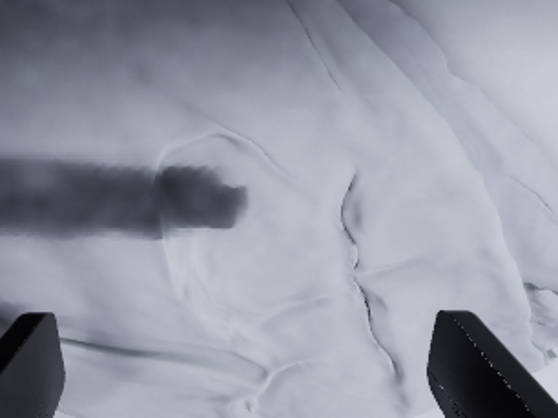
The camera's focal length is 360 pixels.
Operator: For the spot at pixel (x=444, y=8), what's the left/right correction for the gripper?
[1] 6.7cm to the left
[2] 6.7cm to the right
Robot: [2]
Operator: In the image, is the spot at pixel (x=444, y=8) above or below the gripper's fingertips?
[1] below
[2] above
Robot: [2]
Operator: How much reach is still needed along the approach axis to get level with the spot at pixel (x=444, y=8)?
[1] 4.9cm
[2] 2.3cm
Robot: [1]
